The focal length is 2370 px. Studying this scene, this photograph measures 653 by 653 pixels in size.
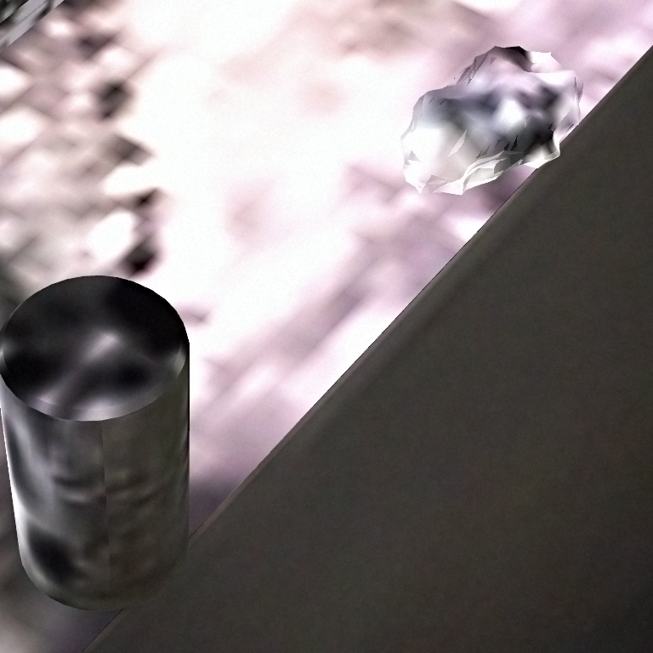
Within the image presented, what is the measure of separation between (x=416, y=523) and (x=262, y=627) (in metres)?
0.09

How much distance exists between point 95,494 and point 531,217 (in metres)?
0.20

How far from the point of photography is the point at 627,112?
0.70 m

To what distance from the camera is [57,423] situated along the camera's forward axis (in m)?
0.51

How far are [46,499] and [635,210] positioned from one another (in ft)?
0.95

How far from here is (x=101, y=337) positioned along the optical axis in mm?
517

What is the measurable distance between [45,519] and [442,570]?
253 mm

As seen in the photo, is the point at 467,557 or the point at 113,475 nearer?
the point at 113,475

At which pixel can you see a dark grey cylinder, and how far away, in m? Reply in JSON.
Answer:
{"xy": [116, 447], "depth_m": 0.512}

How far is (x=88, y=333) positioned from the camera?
0.52m

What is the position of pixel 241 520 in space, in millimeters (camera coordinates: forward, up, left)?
(595, -49, 21)

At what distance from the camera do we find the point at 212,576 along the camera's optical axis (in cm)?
59.7

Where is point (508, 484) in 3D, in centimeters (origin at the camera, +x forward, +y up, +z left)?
(78.1, -5.2, -6.0)

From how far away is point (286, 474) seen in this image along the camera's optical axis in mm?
607

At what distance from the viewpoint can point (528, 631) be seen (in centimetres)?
89.7

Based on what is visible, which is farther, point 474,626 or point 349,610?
point 474,626

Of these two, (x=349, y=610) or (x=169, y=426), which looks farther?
(x=349, y=610)

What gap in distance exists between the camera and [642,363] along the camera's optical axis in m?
0.85
